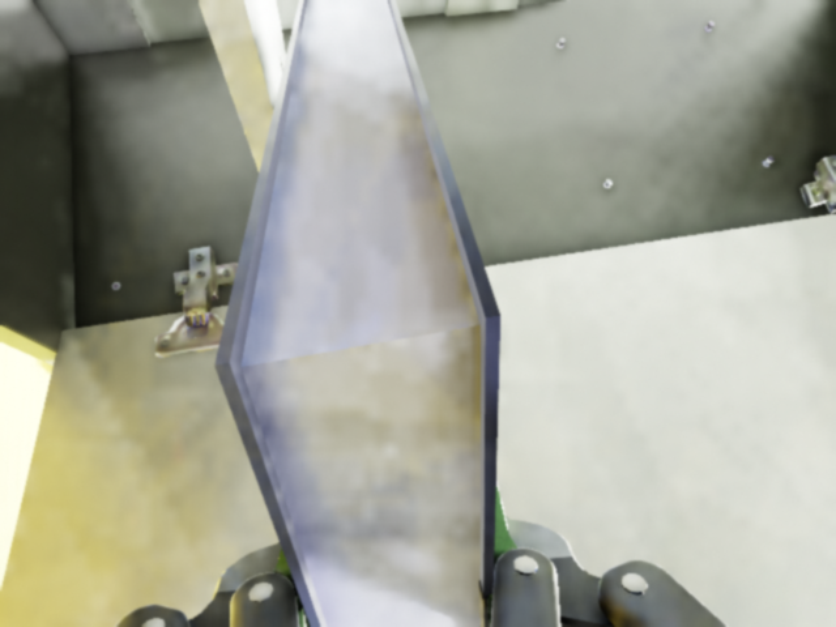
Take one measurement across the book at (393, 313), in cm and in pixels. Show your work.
True size: about 3.7 cm
Endpoints: (226, 313), (500, 313)
Size in pixels = 500 - 226 = 274 px
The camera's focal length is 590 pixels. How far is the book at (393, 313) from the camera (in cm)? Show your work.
Distance from the camera = focal length * true size / size in pixels = 590 * 3.7 / 274 = 8.0 cm
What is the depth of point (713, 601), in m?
0.322
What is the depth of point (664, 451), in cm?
37.8
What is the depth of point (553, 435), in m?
0.386
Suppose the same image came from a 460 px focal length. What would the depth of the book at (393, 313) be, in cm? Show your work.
Distance from the camera = focal length * true size / size in pixels = 460 * 3.7 / 274 = 6.2 cm
